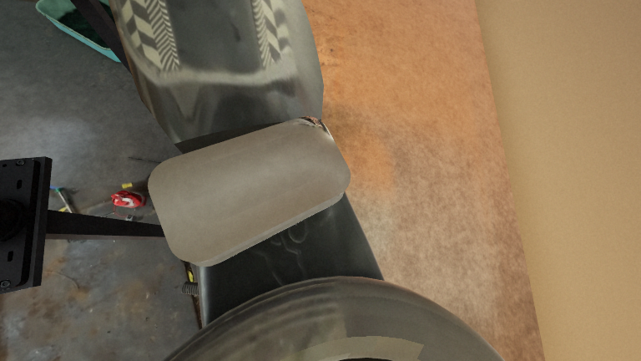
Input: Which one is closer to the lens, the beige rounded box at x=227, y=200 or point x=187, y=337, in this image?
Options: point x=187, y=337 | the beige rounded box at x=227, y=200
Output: the beige rounded box at x=227, y=200
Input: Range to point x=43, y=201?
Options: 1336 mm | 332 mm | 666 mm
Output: 332 mm
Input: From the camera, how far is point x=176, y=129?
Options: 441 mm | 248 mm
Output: 248 mm
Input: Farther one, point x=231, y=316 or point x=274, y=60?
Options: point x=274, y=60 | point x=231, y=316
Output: point x=274, y=60
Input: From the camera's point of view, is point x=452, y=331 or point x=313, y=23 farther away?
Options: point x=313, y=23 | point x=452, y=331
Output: point x=313, y=23
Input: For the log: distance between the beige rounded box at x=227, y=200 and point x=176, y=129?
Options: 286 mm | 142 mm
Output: 142 mm
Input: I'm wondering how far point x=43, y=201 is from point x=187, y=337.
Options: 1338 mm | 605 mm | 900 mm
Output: 900 mm
